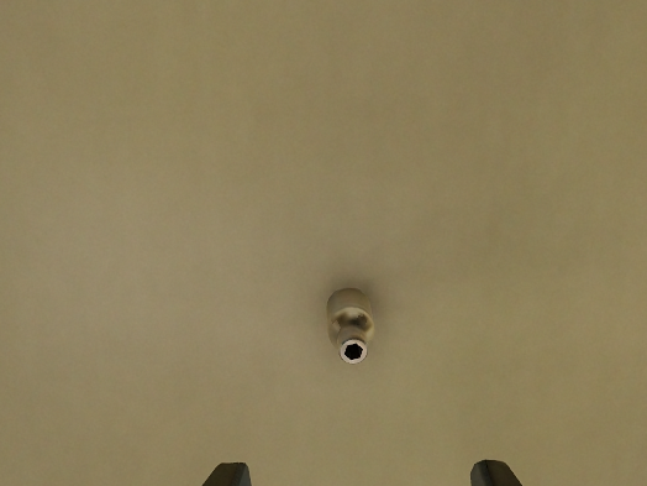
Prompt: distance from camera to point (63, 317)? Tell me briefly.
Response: The depth of point (63, 317) is 15.4 centimetres.

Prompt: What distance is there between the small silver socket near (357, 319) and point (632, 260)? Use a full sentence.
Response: The distance from the small silver socket near (357, 319) to point (632, 260) is 7.8 centimetres.

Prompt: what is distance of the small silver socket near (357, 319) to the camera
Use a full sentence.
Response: The depth at the small silver socket near (357, 319) is 13.9 centimetres.

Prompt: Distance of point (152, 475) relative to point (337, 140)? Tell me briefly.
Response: The estimated distance from point (152, 475) to point (337, 140) is 11.1 centimetres.

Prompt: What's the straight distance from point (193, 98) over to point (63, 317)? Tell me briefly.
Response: distance from point (193, 98) to point (63, 317) is roughly 6.6 centimetres

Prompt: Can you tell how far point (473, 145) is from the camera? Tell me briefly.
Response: Point (473, 145) has a depth from the camera of 14.3 centimetres.

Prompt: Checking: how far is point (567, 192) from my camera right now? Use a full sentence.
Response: In this image, the depth of point (567, 192) is roughly 14.7 centimetres.

